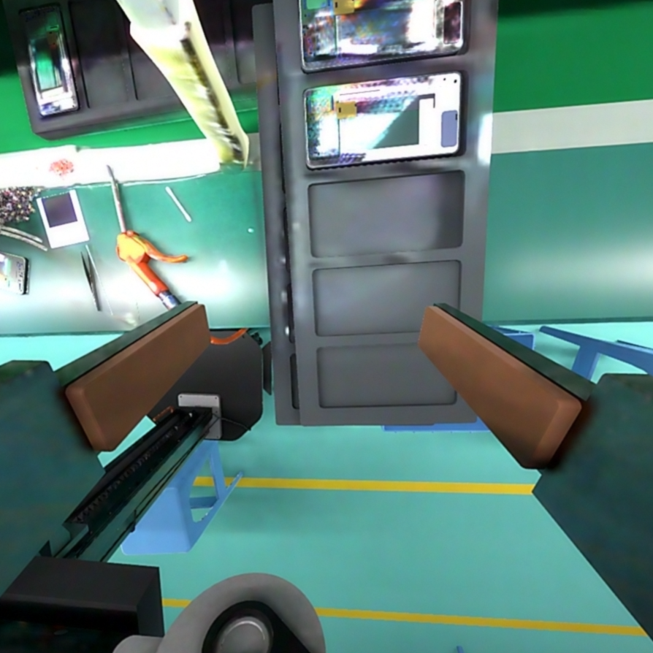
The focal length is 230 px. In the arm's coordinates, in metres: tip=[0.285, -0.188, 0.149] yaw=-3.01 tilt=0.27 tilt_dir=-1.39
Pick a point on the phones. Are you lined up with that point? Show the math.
Phones: pixel (370, 23)
Going straight down, the gripper lands at: (316, 303)
Offset right in the image ≈ 0.052 m
Offset up in the image ≈ 0.290 m
Image right, in the arm's axes = (cos(yaw), sin(yaw)) = (cos(-3.01), sin(-3.01)) = (-0.991, -0.131)
Image up, in the arm's axes = (-sin(yaw), cos(yaw)) = (0.131, -0.991)
Move = offset right · image right + offset up · image up = 0.052 · (-0.991, -0.131) + 0.290 · (0.131, -0.991) = (-0.014, -0.294) m
Target = tip + move = (0.285, -0.188) + (-0.014, -0.294) = (0.271, -0.482) m
Distance to move = √((-0.014)² + (-0.294)²) = 0.294 m
Lined up (within 0.02 m)? 0.294 ≥ 0.02, so no
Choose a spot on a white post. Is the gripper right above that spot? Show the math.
White post: pixel (169, 4)
Going straight down, the gripper lands at: (316, 303)
Offset right in the image ≈ -0.137 m
Offset up in the image ≈ 0.271 m
Image right, in the arm's axes = (cos(yaw), sin(yaw)) = (cos(-3.01), sin(-3.01)) = (-0.991, -0.131)
Image up, in the arm's axes = (-sin(yaw), cos(yaw)) = (0.131, -0.991)
Move = offset right · image right + offset up · image up = -0.137 · (-0.991, -0.131) + 0.271 · (0.131, -0.991) = (0.171, -0.251) m
Target = tip + move = (0.285, -0.188) + (0.171, -0.251) = (0.456, -0.439) m
Distance to move = √(0.171² + (-0.251)²) = 0.304 m
Lined up (within 0.02 m)? 0.304 ≥ 0.02, so no
